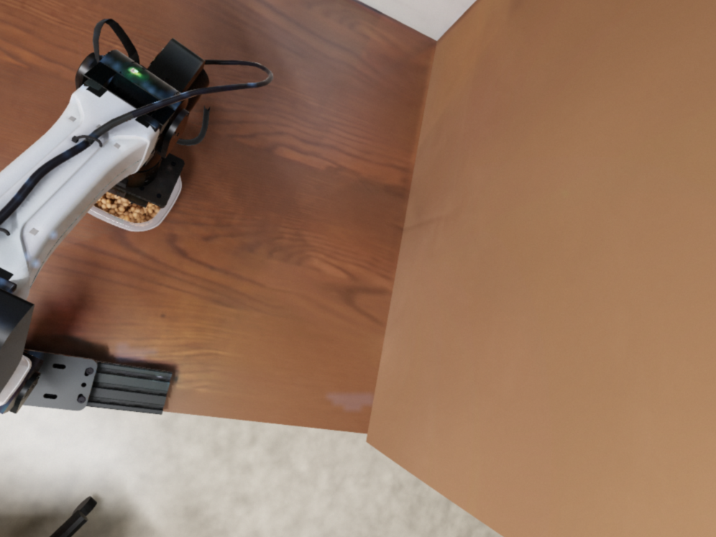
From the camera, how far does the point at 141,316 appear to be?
0.715 meters

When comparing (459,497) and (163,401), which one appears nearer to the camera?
(459,497)

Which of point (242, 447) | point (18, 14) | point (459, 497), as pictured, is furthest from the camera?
point (242, 447)

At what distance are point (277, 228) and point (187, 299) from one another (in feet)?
0.623

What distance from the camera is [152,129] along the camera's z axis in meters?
0.375

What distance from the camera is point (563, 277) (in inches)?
20.12

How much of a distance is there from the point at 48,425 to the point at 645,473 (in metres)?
1.418

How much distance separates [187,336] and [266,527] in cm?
104.5

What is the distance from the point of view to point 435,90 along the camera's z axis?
92.9cm

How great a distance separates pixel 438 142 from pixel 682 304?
1.818ft

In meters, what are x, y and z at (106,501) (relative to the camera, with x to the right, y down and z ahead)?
(-0.706, 0.654, 1.319)

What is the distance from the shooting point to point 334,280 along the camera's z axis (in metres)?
0.853

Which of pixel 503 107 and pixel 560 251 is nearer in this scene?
pixel 560 251

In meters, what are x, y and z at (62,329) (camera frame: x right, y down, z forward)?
(-0.424, 0.087, 0.671)

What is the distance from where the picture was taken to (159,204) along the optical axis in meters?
0.555

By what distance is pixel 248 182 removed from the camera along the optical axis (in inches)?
31.38

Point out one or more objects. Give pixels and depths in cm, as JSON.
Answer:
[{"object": "clear plastic container", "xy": [157, 221], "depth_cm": 66.1}]

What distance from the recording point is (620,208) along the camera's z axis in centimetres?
46.6
